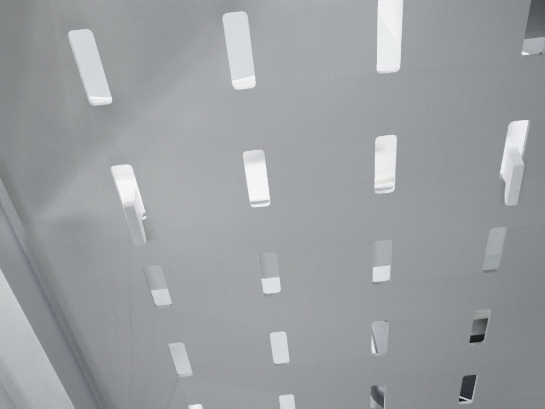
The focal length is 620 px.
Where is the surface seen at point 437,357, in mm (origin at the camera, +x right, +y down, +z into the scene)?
(68, 63, 254)

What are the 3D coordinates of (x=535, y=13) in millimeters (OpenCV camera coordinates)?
(69, -50, 163)

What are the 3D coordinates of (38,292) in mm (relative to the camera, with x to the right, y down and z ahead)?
(-78, 29, 207)

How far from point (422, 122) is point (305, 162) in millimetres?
36

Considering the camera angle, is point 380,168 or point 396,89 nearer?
point 396,89

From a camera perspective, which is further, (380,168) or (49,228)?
(380,168)

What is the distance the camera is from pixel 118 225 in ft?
0.65

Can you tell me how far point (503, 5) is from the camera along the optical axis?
0.16 metres

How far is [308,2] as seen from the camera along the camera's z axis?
0.16m

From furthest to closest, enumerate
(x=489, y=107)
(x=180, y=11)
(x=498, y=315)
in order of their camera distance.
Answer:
(x=498, y=315)
(x=489, y=107)
(x=180, y=11)

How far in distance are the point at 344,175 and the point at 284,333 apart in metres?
0.75

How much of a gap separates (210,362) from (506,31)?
16.2cm

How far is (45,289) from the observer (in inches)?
8.22

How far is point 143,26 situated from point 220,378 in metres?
0.15

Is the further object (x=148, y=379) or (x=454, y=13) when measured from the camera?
(x=148, y=379)

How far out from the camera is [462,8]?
15.9 centimetres

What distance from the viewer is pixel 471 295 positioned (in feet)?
0.76

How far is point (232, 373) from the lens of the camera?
25.2cm

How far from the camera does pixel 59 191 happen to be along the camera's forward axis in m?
0.19

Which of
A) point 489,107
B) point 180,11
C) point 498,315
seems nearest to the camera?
point 180,11

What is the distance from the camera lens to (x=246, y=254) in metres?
0.21

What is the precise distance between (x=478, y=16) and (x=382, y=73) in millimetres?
28
